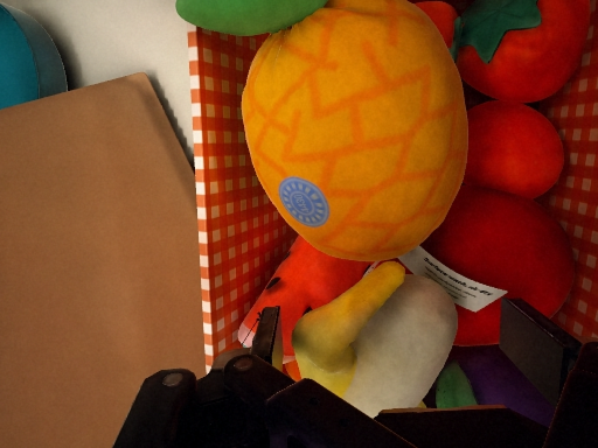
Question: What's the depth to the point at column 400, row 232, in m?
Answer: Close to 0.138 metres.

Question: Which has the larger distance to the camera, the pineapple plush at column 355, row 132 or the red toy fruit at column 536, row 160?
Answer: The red toy fruit is the more distant one.

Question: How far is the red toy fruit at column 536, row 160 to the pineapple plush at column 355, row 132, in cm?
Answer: Roughly 10.1 centimetres.

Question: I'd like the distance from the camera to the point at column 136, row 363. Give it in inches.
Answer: 9.5 inches from the camera.

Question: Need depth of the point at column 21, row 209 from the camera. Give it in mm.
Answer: I'd estimate 225 millimetres.

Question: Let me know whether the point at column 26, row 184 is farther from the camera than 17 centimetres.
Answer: yes

